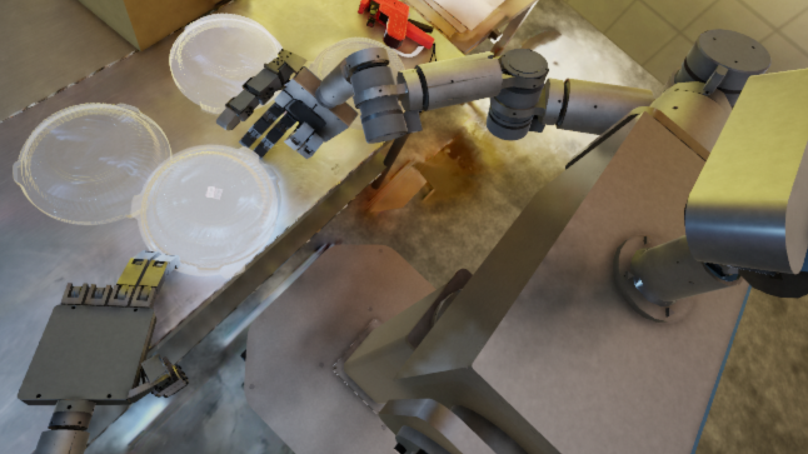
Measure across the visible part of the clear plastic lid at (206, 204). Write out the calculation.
Real span ≈ 24.1 cm
Edges: (158, 166), (262, 248)
Span in the image = sqrt((262 - 158)^2 + (248 - 166)^2) = 132 px
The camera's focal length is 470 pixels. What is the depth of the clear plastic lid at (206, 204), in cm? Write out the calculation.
Distance from the camera = focal length * real span / span in the image = 470 * 24.1 / 132 = 85.8 cm
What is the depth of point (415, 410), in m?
0.339
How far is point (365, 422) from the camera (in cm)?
120.7
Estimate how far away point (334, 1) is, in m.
1.224
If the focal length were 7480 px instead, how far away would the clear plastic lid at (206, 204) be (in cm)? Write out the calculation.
Distance from the camera = focal length * real span / span in the image = 7480 * 24.1 / 132 = 1365.7 cm
